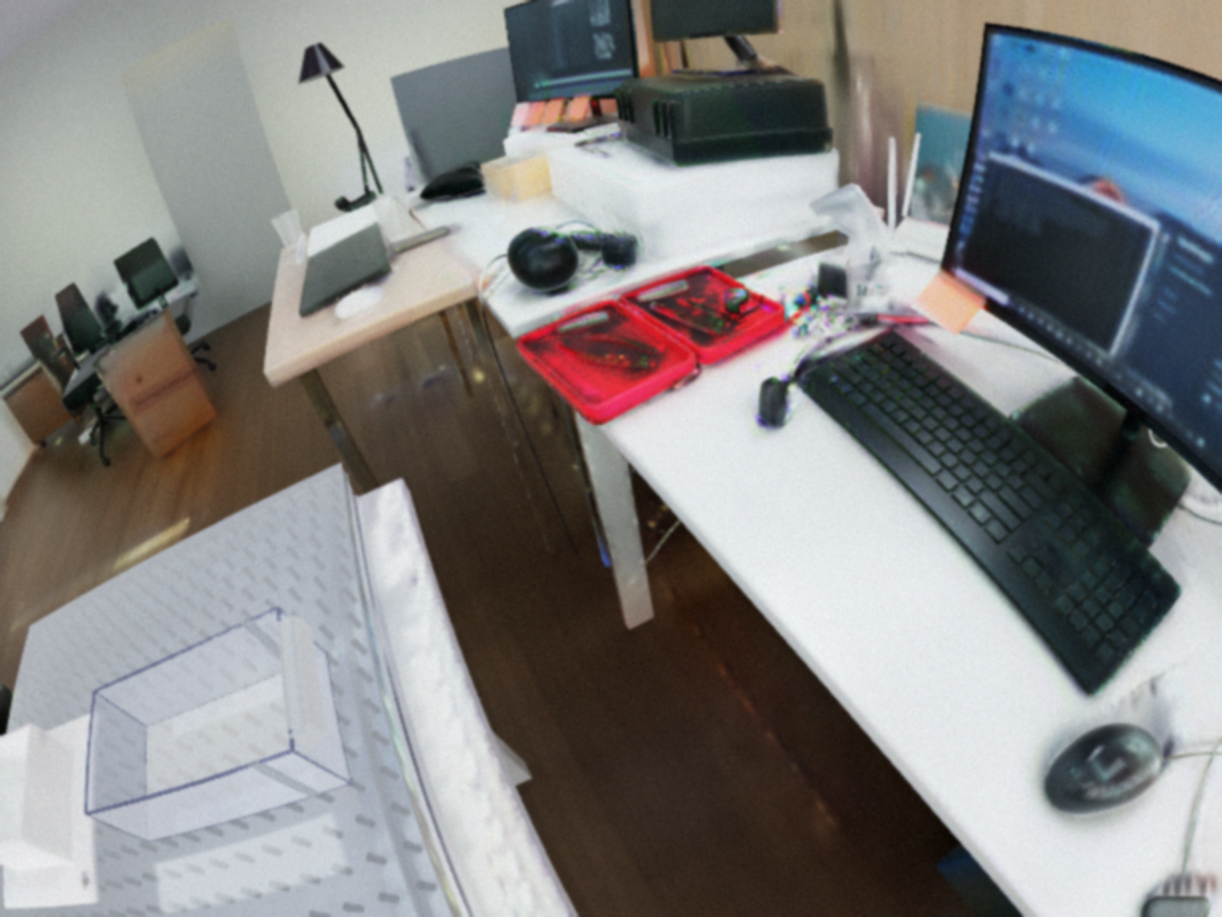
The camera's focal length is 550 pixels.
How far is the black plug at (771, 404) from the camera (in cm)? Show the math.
True size ≈ 4.7 cm
Endpoints: (771, 377), (771, 425)
Apparent size = 425 - 377 = 48 px
Distance = focal length × true size / apparent size = 550 × 4.7 / 48 = 53.9 cm
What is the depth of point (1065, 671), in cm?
28.3
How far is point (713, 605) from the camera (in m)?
1.171
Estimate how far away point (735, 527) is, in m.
0.439
